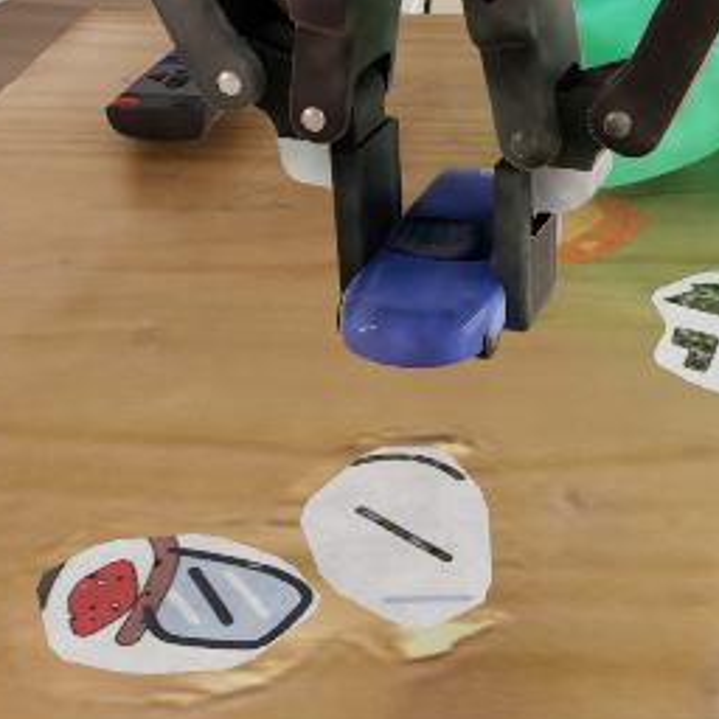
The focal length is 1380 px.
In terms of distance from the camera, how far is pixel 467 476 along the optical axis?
33.5 cm

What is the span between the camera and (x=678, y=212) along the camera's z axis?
0.451 metres

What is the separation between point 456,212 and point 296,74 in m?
0.045

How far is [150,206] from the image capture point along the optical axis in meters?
0.477

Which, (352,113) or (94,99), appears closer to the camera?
(352,113)

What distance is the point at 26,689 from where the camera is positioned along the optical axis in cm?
28.7

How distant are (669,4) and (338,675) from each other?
0.146m

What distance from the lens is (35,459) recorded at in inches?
13.95

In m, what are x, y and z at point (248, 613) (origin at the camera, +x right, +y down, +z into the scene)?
(-0.022, 0.053, 0.300)

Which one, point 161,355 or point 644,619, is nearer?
point 644,619

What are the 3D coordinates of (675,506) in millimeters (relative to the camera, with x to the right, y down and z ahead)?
(74, 35, 319)

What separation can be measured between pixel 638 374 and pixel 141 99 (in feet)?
0.771

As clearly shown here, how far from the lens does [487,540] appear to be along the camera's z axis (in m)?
0.314

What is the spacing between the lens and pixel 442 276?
27.5 centimetres

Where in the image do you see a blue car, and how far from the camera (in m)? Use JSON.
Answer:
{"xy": [439, 279], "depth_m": 0.274}

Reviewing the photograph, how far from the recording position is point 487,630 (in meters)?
0.290

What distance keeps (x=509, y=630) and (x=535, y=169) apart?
3.78 inches
